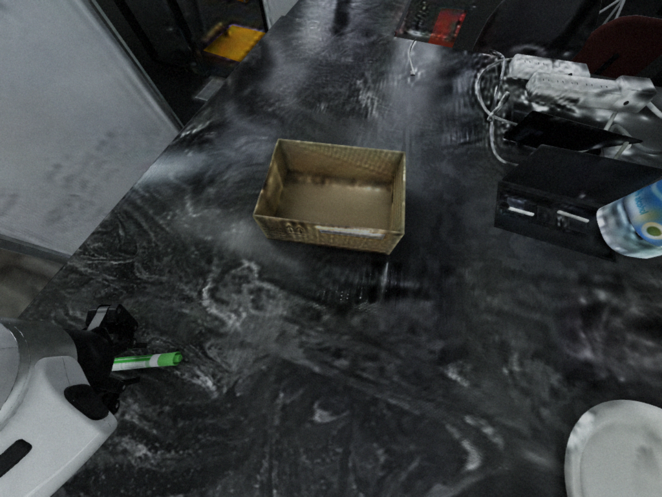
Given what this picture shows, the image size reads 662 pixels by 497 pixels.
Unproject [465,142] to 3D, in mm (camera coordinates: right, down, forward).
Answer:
(311, -243, 491)

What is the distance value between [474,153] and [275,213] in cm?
45.8

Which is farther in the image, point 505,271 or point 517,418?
point 505,271

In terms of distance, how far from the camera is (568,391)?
1.016ft

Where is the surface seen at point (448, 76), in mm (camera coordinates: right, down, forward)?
(322, -468, 582)

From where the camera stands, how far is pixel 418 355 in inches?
12.88

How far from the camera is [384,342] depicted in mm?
334

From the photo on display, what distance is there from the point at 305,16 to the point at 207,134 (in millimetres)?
573

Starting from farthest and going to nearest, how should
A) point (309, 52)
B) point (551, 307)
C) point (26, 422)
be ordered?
point (309, 52)
point (551, 307)
point (26, 422)

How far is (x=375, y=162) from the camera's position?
398 millimetres

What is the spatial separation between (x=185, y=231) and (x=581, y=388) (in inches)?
27.18

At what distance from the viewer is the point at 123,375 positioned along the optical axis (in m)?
0.318

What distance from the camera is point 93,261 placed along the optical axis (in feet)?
1.262

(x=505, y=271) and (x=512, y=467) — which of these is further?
(x=505, y=271)

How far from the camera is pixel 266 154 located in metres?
0.479

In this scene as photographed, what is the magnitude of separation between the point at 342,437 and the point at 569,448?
28.5 cm

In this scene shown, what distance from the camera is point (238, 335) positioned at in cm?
33.8
